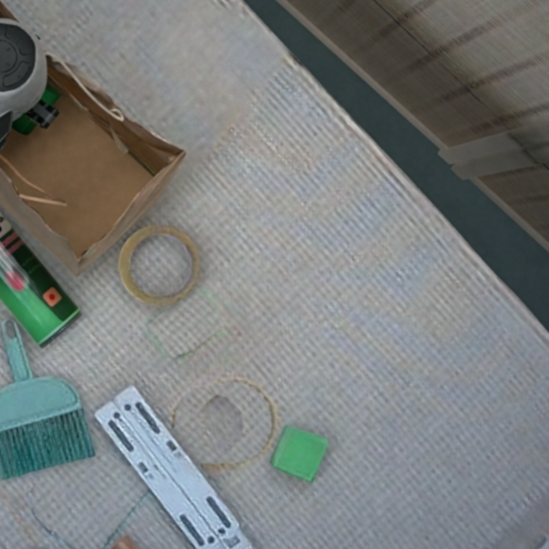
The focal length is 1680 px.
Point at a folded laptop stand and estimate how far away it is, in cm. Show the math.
Pixel: (168, 444)
Edges: (161, 502), (200, 473)
Apparent span = sqrt((200 - 161)^2 + (502 - 473)^2) = 49 px
True span: about 6.1 cm
Depth = focal length * true span / apparent span = 1680 * 6.1 / 49 = 209.1 cm
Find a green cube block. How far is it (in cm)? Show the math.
Pixel: (291, 445)
Edges: (290, 473), (307, 431)
Apparent span = sqrt((307 - 290)^2 + (473 - 431)^2) = 45 px
True span: about 5.9 cm
Depth = focal length * true span / apparent span = 1680 * 5.9 / 45 = 220.3 cm
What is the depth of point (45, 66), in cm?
167.8
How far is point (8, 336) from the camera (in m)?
2.107
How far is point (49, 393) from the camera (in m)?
2.108
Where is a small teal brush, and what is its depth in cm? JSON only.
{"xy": [30, 406], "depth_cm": 210.6}
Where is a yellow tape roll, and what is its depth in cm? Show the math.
Pixel: (184, 245)
Edges: (118, 265), (199, 265)
Apparent span = 199 - 118 = 81 px
True span: about 10.1 cm
Depth = focal length * true span / apparent span = 1680 * 10.1 / 81 = 209.5 cm
